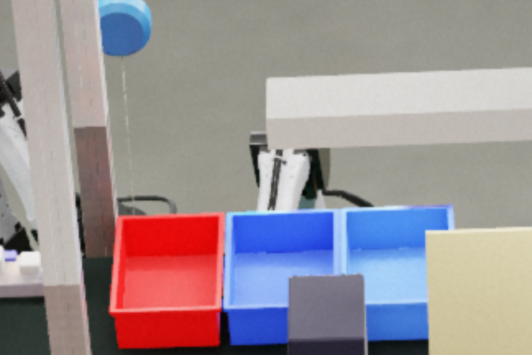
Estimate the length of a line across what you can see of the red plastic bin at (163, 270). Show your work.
Physical span ≈ 13.1 cm
Edge pixels: (111, 280), (222, 280)
Span in pixels = 222 − 111 = 111 px
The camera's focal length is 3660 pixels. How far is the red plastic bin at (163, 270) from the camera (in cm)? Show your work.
Depth = focal length × physical span ÷ span in pixels = 3660 × 13.1 ÷ 111 = 431.9 cm
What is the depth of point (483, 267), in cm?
393.4
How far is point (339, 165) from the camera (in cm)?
670.7
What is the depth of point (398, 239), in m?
4.384
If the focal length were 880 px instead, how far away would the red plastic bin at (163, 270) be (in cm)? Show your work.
Depth = focal length × physical span ÷ span in pixels = 880 × 13.1 ÷ 111 = 103.9 cm
